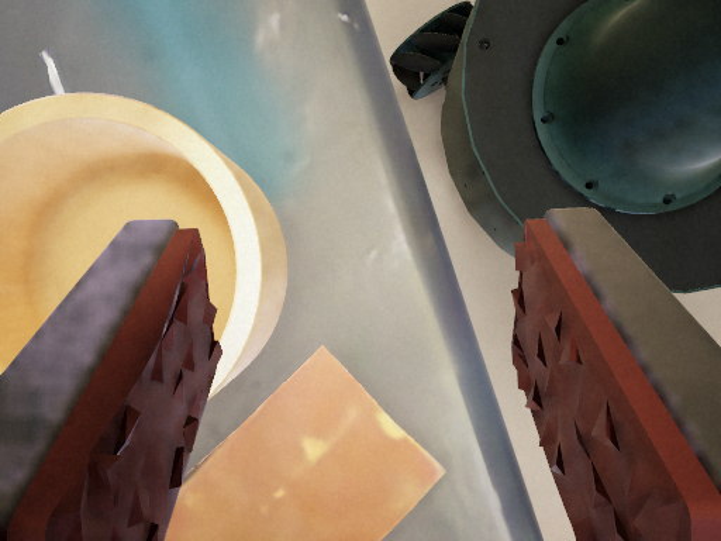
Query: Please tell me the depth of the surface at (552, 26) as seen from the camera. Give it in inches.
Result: It's 31.0 inches away.
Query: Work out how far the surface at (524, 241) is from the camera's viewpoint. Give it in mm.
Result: Maybe 71 millimetres.
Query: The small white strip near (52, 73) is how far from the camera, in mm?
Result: Depth: 235 millimetres.
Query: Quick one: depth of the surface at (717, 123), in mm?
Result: Looks like 551 millimetres.
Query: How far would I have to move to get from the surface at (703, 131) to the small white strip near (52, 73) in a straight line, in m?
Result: Best guess: 0.513 metres.
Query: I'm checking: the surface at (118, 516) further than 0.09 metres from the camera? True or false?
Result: False
